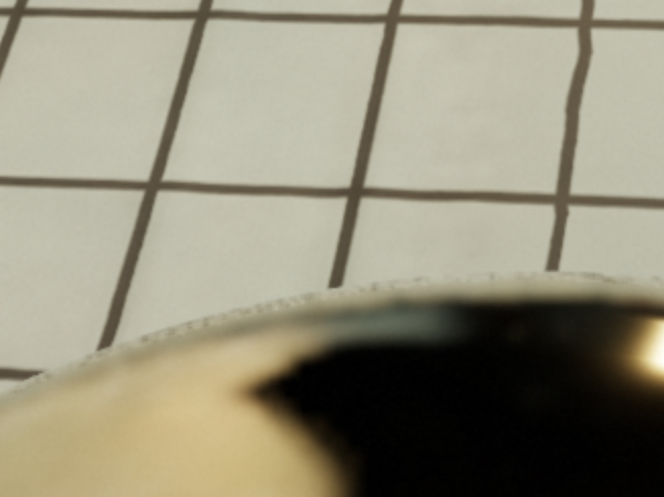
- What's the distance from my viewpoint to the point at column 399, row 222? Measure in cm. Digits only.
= 44.1
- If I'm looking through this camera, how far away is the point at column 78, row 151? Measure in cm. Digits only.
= 46.5
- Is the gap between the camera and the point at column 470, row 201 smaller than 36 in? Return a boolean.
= True
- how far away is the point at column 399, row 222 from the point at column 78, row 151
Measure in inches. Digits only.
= 2.7
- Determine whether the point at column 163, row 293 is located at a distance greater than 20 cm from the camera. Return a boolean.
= True
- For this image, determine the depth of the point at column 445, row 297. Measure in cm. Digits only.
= 21.7
